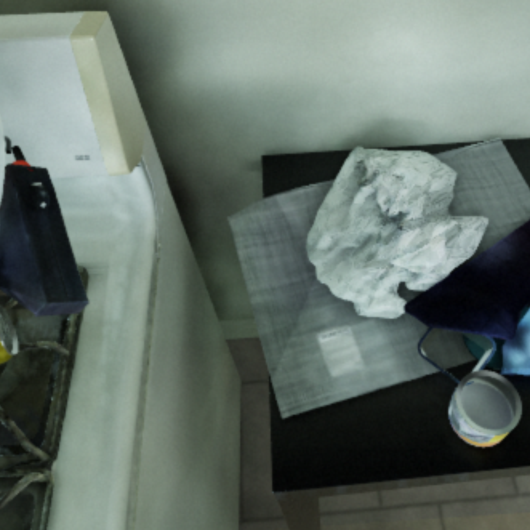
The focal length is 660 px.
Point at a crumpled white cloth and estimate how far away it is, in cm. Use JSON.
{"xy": [383, 234], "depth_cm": 89.2}
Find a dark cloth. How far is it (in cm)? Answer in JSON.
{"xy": [513, 277], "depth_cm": 91.6}
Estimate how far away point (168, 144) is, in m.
1.03
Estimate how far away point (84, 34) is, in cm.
56.8
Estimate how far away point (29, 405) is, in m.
0.68
